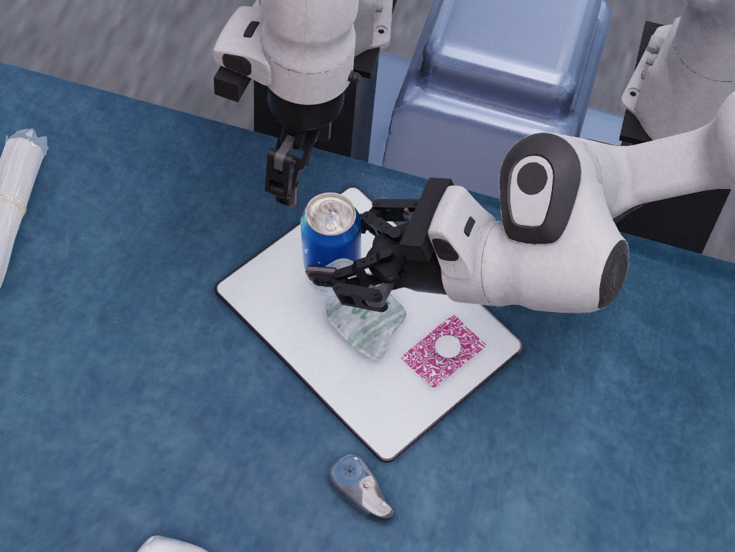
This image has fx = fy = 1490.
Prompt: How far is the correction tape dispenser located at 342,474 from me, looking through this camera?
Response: Roughly 1.61 m from the viewpoint.

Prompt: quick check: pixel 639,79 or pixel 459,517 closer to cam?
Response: Going with pixel 459,517.

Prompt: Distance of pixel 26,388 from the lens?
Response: That's 1.66 m.

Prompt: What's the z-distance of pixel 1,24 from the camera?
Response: About 2.90 m from the camera.

